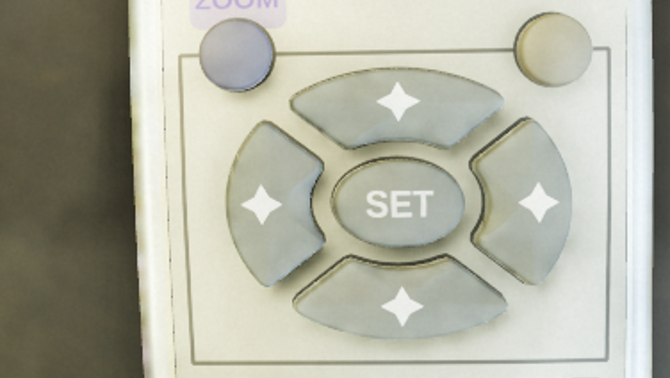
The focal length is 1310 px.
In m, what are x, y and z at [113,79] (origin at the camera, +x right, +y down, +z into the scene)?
(-0.023, -0.011, 0.138)

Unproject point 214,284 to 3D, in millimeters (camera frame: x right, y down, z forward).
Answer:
(-11, 8, 117)

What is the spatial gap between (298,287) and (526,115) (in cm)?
2.5

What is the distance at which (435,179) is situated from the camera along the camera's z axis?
11.4cm

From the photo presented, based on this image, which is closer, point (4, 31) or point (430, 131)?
point (430, 131)

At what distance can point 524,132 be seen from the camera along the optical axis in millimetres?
114

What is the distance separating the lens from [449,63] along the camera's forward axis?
11.7cm

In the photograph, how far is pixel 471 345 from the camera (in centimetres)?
11.5

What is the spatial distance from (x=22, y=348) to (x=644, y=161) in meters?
0.07

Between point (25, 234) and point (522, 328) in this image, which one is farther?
point (25, 234)

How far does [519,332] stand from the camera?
11.5 cm

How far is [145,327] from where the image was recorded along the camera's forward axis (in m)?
0.12

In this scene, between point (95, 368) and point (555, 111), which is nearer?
point (555, 111)

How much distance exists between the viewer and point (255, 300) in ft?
0.38

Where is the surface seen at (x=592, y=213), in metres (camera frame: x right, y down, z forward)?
(0.023, 0.002, 0.116)

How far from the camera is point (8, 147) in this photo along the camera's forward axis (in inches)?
5.46

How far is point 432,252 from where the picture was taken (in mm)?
115

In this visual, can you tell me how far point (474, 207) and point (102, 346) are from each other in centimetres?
4.5
